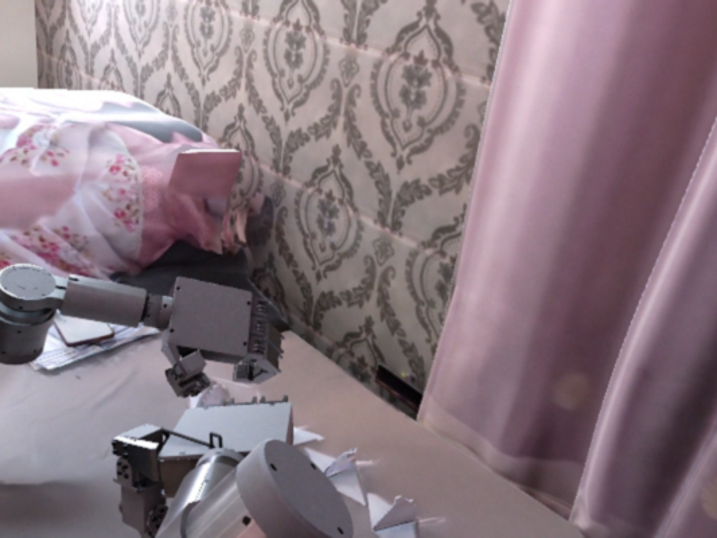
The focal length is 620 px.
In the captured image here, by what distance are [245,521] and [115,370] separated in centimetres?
86.1

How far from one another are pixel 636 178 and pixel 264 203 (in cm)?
95.5

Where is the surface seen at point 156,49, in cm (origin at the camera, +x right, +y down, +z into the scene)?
(-56.5, -61.8, 177.8)

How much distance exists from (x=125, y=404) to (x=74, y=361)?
14.0 cm

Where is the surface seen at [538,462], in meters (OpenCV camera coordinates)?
(0.280, 0.299, 0.955)

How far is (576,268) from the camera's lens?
82.9cm

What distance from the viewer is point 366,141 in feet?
4.069

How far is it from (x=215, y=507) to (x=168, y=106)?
1.662 m

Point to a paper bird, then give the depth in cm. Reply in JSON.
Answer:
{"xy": [380, 515], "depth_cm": 85.6}

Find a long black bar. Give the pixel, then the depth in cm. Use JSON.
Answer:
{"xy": [410, 398], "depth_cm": 125.5}

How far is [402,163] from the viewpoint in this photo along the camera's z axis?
1180 mm

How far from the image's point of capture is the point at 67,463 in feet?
2.841

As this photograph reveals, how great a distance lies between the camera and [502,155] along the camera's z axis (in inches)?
34.24

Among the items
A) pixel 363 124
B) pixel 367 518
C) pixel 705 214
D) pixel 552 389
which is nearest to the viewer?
pixel 705 214

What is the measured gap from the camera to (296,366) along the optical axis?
115.9cm

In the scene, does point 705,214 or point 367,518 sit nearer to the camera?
point 705,214

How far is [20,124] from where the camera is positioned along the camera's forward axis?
125.3 centimetres

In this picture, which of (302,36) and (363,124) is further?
(302,36)

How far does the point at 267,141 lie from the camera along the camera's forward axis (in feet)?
4.852
